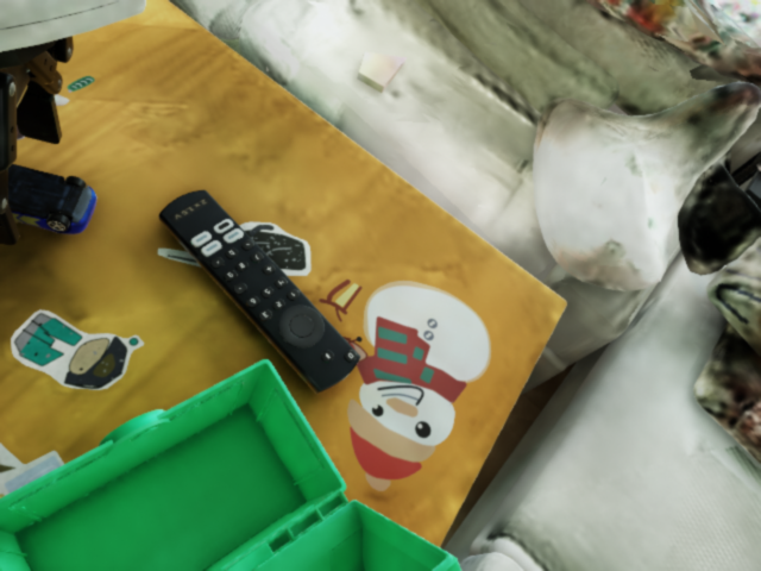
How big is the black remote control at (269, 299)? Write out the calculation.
Physical size ≈ 15.6 cm
Endpoints: (176, 198), (342, 379)
Size in pixels = √((342 − 176)² + (379 − 198)²) = 246 px
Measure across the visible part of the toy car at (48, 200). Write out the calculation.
Physical size ≈ 3.3 cm
Endpoints: (43, 228), (54, 175)
Size in pixels = √((54 − 43)² + (228 − 175)²) = 54 px
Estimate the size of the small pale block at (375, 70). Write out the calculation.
Physical size ≈ 8.0 cm
Endpoints: (360, 66), (395, 75)
Size in pixels = √((395 − 360)² + (75 − 66)²) = 36 px
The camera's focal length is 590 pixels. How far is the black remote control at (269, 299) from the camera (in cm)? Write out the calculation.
Depth = focal length × physical size ÷ size in pixels = 590 × 15.6 ÷ 246 = 37.4 cm
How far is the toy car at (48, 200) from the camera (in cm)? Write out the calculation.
Depth = focal length × physical size ÷ size in pixels = 590 × 3.3 ÷ 54 = 36.1 cm
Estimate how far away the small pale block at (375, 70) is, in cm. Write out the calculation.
Depth = focal length × physical size ÷ size in pixels = 590 × 8.0 ÷ 36 = 131.1 cm
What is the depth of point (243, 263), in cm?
36.9
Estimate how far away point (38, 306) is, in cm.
33.5
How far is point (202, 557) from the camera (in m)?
0.302
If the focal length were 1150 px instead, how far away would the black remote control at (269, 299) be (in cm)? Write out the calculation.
Depth = focal length × physical size ÷ size in pixels = 1150 × 15.6 ÷ 246 = 72.9 cm
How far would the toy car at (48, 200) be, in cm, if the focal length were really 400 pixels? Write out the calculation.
Depth = focal length × physical size ÷ size in pixels = 400 × 3.3 ÷ 54 = 24.4 cm
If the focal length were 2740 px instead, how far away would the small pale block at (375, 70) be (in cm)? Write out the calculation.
Depth = focal length × physical size ÷ size in pixels = 2740 × 8.0 ÷ 36 = 608.9 cm
